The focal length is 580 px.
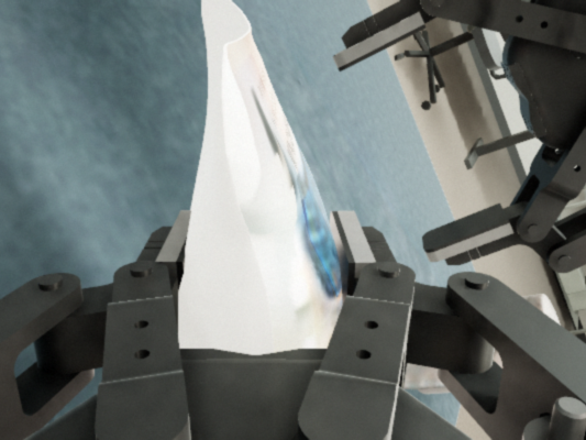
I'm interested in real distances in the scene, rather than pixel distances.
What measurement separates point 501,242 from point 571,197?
0.034 meters

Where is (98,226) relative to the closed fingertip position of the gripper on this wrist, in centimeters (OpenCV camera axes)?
(-9.0, -0.5, 11.6)

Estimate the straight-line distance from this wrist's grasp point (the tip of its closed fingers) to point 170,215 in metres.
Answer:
0.174

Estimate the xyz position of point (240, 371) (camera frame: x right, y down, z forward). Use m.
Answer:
(-0.009, 0.026, 0.098)

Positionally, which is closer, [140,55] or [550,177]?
[550,177]

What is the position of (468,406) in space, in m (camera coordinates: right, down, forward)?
(0.037, 0.039, 0.122)

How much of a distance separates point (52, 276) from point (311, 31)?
493 millimetres

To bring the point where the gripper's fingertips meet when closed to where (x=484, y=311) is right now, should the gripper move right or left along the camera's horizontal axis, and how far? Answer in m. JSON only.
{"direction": "right", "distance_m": 0.045}

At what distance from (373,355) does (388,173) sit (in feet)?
1.832

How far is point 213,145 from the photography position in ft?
0.325

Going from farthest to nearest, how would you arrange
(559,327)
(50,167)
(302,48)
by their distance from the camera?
(302,48) > (50,167) > (559,327)

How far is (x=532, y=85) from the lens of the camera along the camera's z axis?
222 millimetres

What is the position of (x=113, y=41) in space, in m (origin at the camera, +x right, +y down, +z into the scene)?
(-0.103, -0.103, 0.332)

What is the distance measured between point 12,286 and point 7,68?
10.3 cm

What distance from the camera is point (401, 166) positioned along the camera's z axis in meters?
0.680

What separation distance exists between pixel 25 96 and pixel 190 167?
0.110 metres

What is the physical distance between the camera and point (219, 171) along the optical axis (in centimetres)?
9.8

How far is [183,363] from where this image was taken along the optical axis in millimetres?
100

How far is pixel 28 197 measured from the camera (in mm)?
258

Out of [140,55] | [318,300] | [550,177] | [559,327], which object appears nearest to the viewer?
[559,327]

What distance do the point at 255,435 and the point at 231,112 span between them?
50 millimetres

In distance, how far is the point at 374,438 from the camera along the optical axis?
0.072m

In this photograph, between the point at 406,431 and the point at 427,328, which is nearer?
the point at 406,431

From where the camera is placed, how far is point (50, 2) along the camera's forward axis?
0.300 meters

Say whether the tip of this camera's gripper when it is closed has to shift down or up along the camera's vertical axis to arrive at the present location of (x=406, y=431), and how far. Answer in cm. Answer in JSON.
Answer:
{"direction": "down", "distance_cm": 2.3}

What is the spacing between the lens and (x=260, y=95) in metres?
0.117
